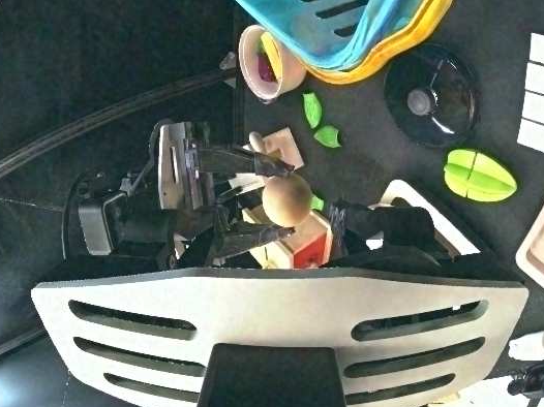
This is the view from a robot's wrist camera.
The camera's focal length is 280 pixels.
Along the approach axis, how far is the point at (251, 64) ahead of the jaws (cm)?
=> 30 centimetres
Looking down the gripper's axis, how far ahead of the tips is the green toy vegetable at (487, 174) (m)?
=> 0.04 metres
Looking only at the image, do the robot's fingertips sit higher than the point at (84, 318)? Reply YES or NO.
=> YES
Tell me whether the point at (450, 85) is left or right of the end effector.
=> Right
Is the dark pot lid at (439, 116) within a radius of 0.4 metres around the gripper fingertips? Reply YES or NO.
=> YES
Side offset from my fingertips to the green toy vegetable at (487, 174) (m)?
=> 0.19 metres right
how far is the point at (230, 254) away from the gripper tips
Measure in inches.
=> 3 inches
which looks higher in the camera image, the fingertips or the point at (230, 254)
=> The fingertips
